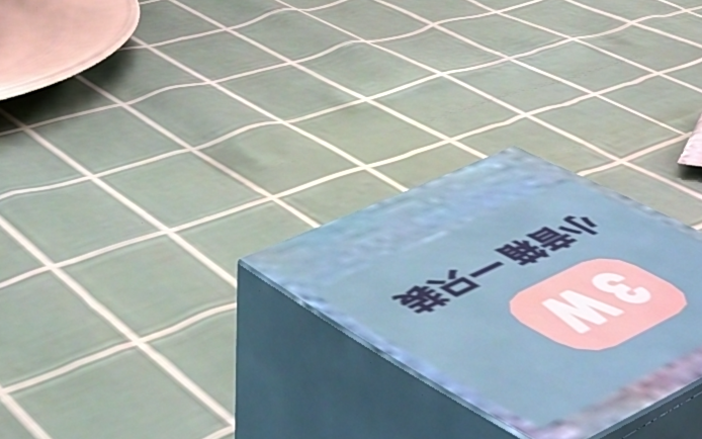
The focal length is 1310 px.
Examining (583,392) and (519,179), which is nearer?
(583,392)

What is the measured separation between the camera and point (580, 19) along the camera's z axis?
0.593m

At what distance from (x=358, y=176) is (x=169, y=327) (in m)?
0.107

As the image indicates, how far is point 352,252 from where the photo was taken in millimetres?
223

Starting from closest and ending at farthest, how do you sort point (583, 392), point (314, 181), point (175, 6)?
point (583, 392) → point (314, 181) → point (175, 6)

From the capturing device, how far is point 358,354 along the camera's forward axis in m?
0.201

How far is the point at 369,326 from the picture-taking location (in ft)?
0.665

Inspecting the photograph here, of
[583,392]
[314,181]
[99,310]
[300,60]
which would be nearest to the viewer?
[583,392]

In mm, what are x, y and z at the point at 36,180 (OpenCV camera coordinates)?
(-102, -13, 429)

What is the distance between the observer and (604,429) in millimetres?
181

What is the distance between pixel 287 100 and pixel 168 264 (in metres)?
0.131

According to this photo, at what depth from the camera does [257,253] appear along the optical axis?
8.71 inches

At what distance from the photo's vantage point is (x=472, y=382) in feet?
0.623

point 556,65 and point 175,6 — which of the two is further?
point 175,6

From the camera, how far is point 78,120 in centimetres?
47.3

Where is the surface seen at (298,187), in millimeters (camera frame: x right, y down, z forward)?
(-17, -10, 430)

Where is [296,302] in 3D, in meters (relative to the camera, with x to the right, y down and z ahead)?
(-0.009, 0.013, 0.210)

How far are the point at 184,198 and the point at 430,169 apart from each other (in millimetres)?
85

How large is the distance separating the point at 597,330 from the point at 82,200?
248 mm

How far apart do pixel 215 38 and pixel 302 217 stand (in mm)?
166

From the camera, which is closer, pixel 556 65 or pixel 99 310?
pixel 99 310

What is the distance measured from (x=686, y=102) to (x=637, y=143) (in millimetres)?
49

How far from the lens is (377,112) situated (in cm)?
48.9
